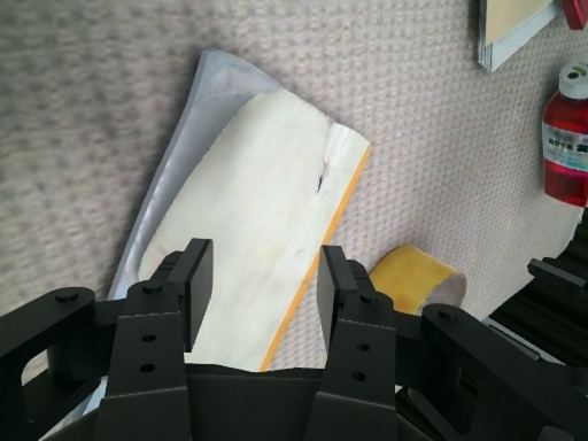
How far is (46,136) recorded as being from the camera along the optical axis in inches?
7.00

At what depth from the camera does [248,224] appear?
9.94 inches

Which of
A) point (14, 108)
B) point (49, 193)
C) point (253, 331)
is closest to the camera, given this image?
point (14, 108)

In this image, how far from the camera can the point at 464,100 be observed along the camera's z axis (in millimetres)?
367

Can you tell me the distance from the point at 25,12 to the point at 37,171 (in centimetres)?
6.0

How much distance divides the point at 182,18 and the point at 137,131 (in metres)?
0.05

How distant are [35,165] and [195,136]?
6.7 centimetres

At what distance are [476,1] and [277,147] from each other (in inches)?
8.07

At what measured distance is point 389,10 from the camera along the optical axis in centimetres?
27.0

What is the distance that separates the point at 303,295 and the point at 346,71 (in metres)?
0.16

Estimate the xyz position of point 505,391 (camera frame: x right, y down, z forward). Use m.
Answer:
(0.040, 0.032, 0.084)

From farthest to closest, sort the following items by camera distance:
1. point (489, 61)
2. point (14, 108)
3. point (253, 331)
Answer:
point (489, 61), point (253, 331), point (14, 108)

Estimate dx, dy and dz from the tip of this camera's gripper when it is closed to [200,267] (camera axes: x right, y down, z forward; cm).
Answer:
(-1.8, -0.5, -2.1)

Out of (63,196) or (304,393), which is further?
(63,196)

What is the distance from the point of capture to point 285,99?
0.22m

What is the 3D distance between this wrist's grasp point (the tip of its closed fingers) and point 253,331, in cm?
15.8

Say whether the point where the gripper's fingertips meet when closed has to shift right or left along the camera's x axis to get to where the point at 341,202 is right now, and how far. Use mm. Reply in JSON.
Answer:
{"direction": "right", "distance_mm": 43}

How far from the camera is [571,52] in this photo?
461 millimetres

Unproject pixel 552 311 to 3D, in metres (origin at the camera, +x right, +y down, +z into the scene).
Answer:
(0.521, 0.184, 0.889)

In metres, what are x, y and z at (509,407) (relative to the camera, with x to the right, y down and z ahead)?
(0.041, 0.035, 0.084)

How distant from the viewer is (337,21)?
24.7 cm

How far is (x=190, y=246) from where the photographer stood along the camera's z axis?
14.2 centimetres

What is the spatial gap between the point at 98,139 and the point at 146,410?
6.21 inches

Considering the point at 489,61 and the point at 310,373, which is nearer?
the point at 310,373

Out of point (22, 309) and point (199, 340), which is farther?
point (199, 340)

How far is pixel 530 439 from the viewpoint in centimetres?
7.9

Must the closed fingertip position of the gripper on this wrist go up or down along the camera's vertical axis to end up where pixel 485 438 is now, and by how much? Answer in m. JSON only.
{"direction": "down", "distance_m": 0.026}
